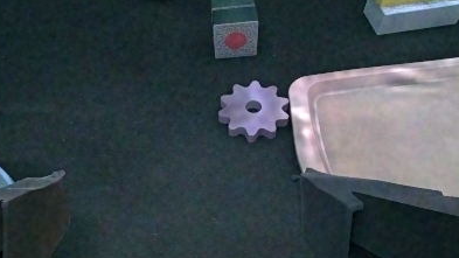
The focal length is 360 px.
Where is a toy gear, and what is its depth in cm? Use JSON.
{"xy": [243, 124], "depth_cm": 27.3}
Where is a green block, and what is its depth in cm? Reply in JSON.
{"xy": [241, 32], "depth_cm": 30.3}
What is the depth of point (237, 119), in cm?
27.6
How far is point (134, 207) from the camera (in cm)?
25.4
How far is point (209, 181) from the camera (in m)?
0.259
